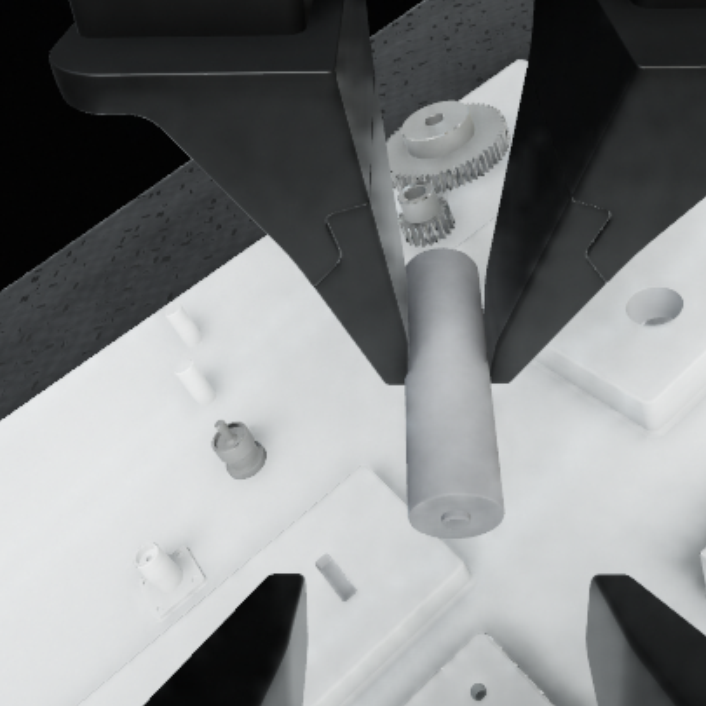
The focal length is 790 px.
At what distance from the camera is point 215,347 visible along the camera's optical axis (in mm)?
329

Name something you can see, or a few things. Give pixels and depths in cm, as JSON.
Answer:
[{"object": "grey cylinder", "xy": [452, 330], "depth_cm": 13.1}, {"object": "small grey gear", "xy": [417, 215], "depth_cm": 31.6}]

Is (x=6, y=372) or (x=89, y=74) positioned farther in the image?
(x=6, y=372)

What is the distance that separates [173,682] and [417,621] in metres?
0.145

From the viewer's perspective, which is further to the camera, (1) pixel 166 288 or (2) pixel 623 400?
(1) pixel 166 288

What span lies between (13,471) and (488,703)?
0.217 metres

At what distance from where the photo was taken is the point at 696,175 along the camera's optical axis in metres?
0.083

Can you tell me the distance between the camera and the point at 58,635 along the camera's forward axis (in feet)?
0.839

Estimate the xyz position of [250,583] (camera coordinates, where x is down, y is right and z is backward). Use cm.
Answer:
(6.3, -2.8, -23.1)

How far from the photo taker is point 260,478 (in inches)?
10.57

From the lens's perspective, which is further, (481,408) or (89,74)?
(481,408)

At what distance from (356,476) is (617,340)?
0.290 feet

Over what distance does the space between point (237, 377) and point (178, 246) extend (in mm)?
133

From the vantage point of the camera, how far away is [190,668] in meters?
0.073

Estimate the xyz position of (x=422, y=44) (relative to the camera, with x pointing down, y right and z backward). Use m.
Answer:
(-0.200, 0.045, -0.487)

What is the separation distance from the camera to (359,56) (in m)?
0.097

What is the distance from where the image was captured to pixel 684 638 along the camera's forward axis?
75mm

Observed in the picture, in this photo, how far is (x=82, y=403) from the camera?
0.337 metres
